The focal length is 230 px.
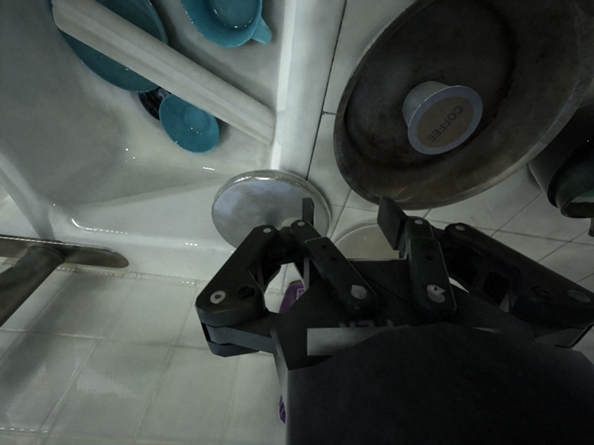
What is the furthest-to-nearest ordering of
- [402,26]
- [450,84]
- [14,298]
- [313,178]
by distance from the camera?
[14,298] → [313,178] → [450,84] → [402,26]

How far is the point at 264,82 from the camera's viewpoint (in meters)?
0.360

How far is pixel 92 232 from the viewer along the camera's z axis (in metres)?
0.372

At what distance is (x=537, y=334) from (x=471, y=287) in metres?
0.038

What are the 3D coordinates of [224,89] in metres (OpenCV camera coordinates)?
(-0.104, -0.192, 0.329)

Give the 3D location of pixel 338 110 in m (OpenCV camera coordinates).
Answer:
(0.029, -0.080, 0.162)

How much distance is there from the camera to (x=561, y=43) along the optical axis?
144 mm

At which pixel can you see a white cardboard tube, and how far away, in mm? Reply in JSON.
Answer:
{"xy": [160, 69], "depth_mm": 298}

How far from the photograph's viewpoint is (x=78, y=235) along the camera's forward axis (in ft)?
1.228

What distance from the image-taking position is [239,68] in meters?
0.353

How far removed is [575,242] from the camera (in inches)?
12.98

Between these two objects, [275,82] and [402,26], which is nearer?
[402,26]

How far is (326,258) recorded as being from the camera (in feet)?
0.299

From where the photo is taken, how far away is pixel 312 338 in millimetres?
68

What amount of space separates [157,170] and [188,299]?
264mm

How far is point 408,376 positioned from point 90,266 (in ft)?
1.882

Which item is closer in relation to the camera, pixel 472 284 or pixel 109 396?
pixel 472 284

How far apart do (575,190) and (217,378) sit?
47.6 centimetres

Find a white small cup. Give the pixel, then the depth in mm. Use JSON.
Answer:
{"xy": [437, 122], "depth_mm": 172}
